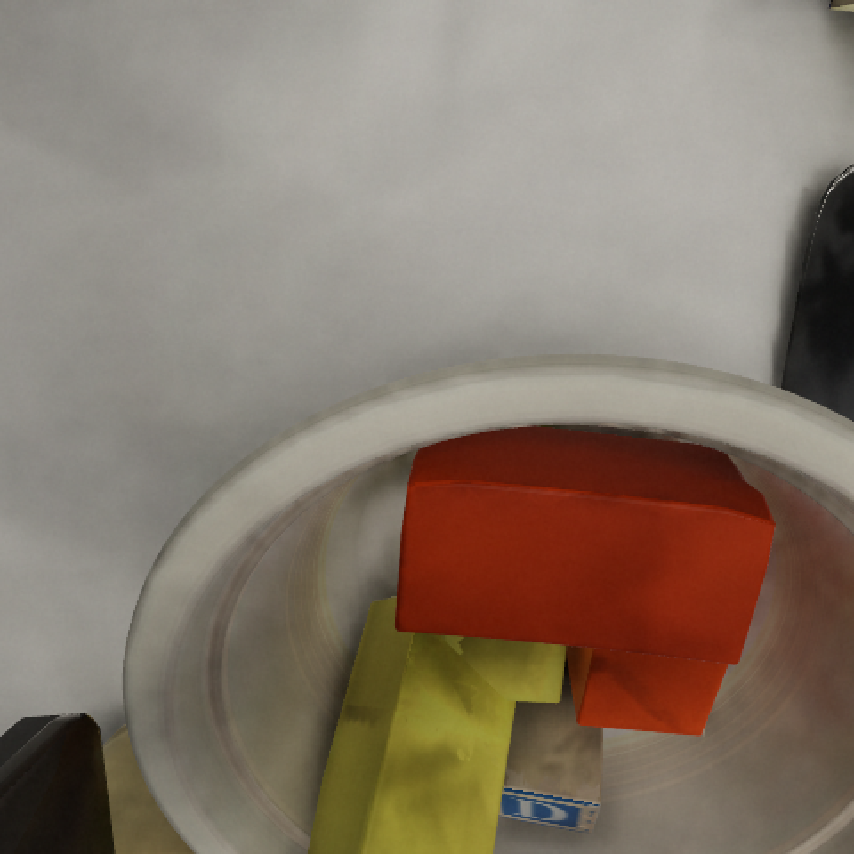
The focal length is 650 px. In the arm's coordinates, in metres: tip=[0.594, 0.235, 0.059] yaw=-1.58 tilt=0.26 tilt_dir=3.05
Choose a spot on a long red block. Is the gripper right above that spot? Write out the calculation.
Long red block: at (575, 497)
Spot straight below the gripper: (497, 539)
Gap right in the picture ~ 0.013 m
Gap up in the picture ~ 0.007 m
Picture right, in the arm's axes = (cos(yaw), sin(yaw)) = (cos(-1.58), sin(-1.58)) = (-0.009, -1.000)
Picture up, in the arm's axes = (-sin(yaw), cos(yaw)) = (1.000, -0.009)
Move = gap right * picture right + gap up * picture up = 0.013 * (-0.009, -1.000) + 0.007 * (1.000, -0.009) = (0.007, -0.013) m
Goal = tip + move = (0.594, 0.235) + (0.007, -0.013) = (0.601, 0.222) m
Distance to move = sqrt(0.007**2 + (-0.013)**2) = 0.015 m
Lined up (within 0.02 m)? 0.015 < 0.02, so yes
